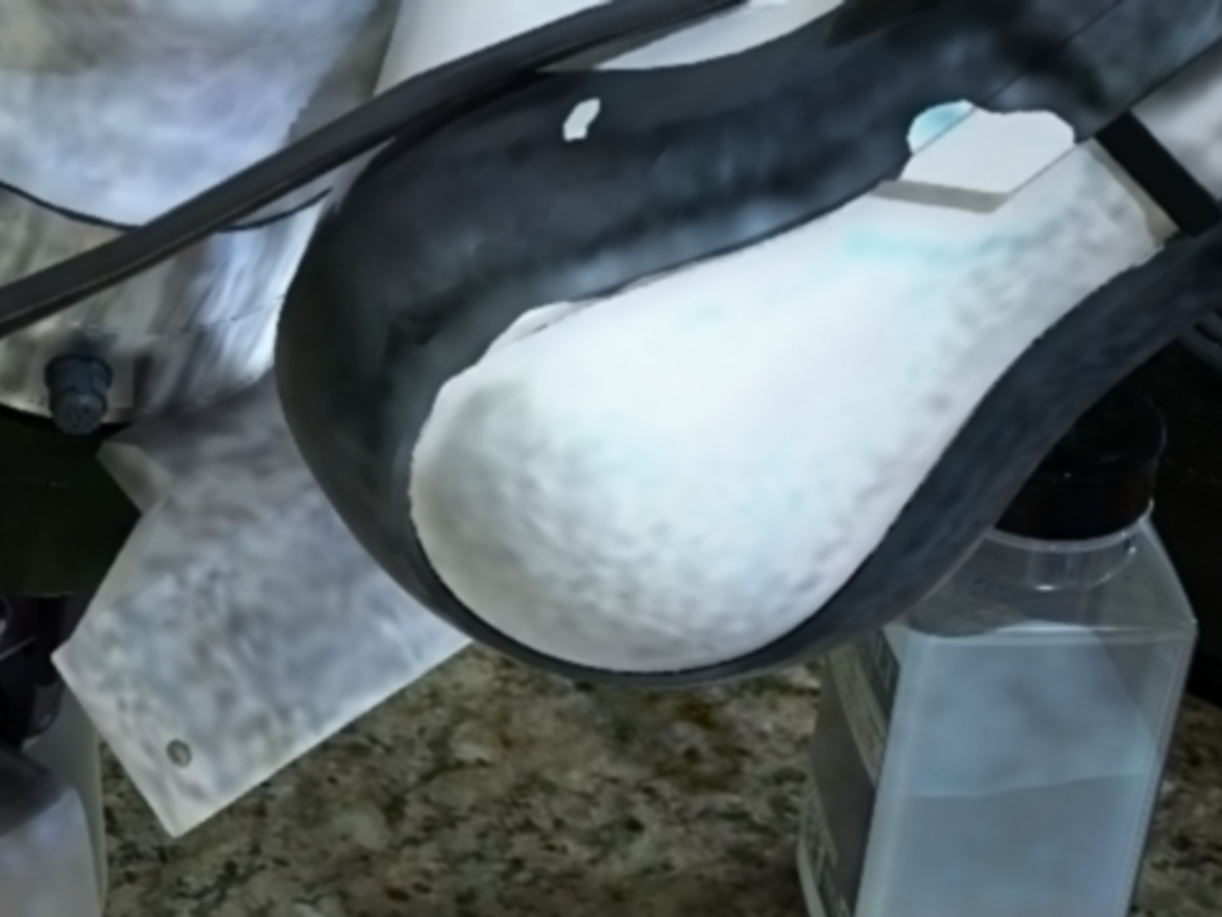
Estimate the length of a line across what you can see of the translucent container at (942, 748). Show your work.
Actual size ≈ 9.5 cm
Opposite edges: (815, 727), (1162, 785)
Size in pixels = √((1162 − 815)² + (785 − 727)²) = 352 px
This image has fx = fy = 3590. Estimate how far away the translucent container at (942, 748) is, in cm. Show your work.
Distance = focal length × actual size / size in pixels = 3590 × 9.5 / 352 = 96.9 cm
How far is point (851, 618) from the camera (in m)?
0.493
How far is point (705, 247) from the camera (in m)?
0.453
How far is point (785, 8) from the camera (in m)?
0.459
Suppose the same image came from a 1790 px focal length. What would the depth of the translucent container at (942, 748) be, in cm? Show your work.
Distance = focal length × actual size / size in pixels = 1790 × 9.5 / 352 = 48.3 cm
